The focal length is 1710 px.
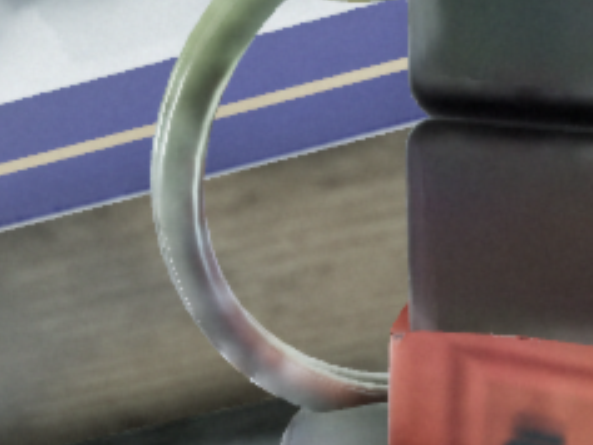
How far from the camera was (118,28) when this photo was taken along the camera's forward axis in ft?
0.77

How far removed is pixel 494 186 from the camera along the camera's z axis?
7.1 centimetres

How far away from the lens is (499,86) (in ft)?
0.23

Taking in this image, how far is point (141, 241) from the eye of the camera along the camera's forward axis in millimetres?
272

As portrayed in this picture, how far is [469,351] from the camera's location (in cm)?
7.2

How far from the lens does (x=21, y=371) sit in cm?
28.8

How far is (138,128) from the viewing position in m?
0.23
